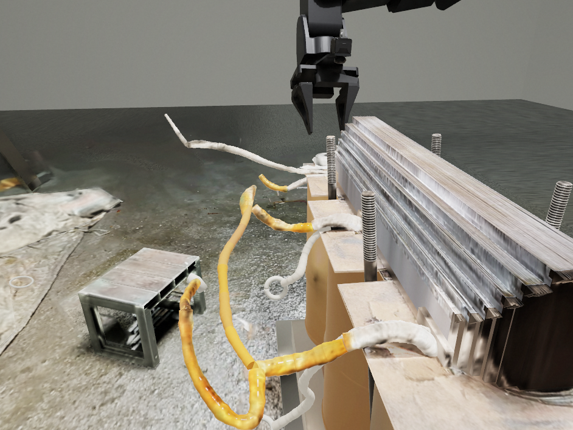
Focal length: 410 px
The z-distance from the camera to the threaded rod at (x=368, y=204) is 13 inches.
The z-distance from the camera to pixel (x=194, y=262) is 43 inches.
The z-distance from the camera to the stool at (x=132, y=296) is 36 inches.
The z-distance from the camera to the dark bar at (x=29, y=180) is 81 inches.
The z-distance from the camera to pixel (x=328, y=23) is 27 inches.
